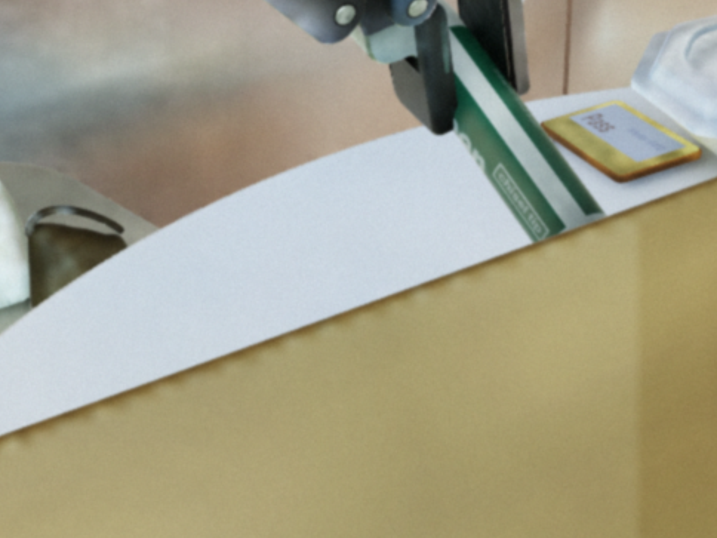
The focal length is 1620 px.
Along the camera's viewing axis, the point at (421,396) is 32.3 cm out.
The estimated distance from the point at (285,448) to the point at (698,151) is 97.2 cm.
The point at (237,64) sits 213.0 cm from the camera.
